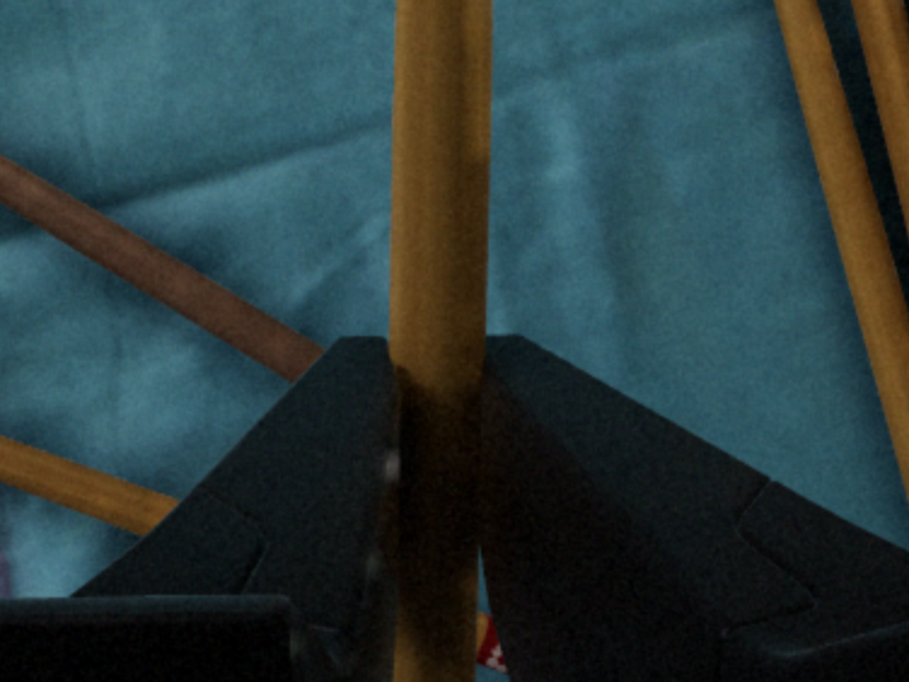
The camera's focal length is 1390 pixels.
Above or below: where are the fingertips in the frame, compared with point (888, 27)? below
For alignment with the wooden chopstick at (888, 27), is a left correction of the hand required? no
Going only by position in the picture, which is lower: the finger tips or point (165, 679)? point (165, 679)
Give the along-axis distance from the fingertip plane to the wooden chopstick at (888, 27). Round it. 11 cm
